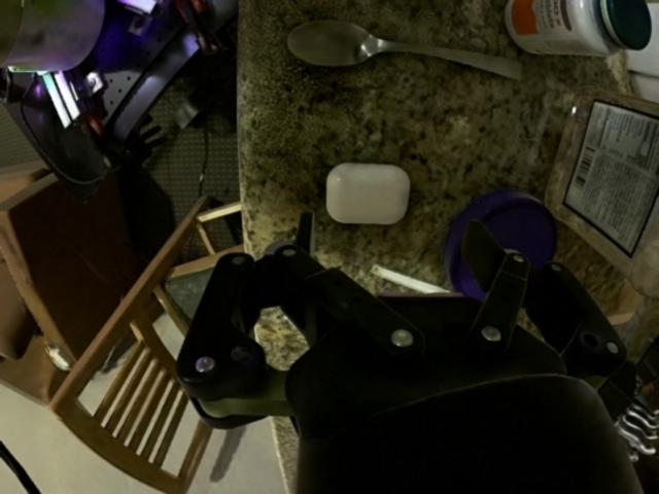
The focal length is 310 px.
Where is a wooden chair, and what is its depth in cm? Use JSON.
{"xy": [175, 296], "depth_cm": 72.7}
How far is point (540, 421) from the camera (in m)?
0.032
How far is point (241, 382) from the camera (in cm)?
7.0
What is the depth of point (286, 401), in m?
0.071
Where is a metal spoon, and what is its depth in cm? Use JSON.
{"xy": [309, 40], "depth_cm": 16.8}
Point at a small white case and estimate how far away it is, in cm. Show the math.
Pixel: (383, 202)
Edges: (326, 192), (408, 194)
Span in pixels = √((408 - 326)² + (194 - 192)²) = 82 px
Physical span ≈ 5.9 cm
Distance = focal length · physical span / span in pixels = 310 · 5.9 / 82 = 22.3 cm
